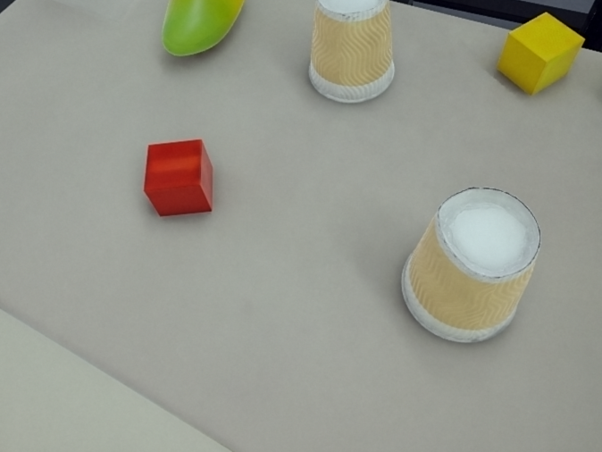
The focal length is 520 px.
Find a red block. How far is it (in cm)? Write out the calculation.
Pixel: (181, 188)
Opposite edges: (174, 142), (181, 214)
Apparent size = sqrt((181 - 174)**2 + (214 - 142)**2) = 72 px
Physical size ~ 5.3 cm
Distance from the camera = focal length * physical size / apparent size = 520 * 5.3 / 72 = 38.3 cm
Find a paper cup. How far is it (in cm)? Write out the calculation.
Pixel: (363, 3)
Opposite edges: (312, 35), (391, 35)
Apparent size = 391 - 312 = 79 px
Physical size ~ 6.0 cm
Distance from the camera = focal length * physical size / apparent size = 520 * 6.0 / 79 = 39.5 cm
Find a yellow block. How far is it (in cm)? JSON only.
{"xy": [525, 59], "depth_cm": 39.4}
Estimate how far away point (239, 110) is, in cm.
43.1
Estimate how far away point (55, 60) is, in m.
0.486
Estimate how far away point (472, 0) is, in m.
1.415
